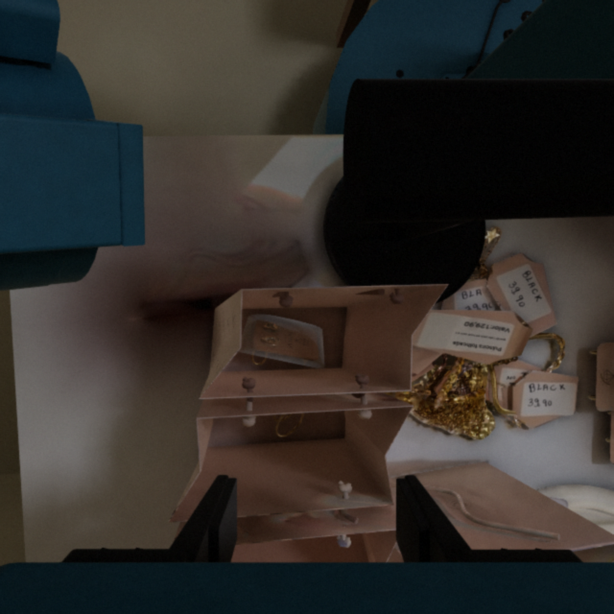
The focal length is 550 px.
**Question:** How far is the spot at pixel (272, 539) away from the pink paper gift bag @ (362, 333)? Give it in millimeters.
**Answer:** 137

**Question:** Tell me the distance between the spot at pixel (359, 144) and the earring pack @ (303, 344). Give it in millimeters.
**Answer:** 214

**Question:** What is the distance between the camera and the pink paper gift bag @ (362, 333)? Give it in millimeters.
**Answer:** 342

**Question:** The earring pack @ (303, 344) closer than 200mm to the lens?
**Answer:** no

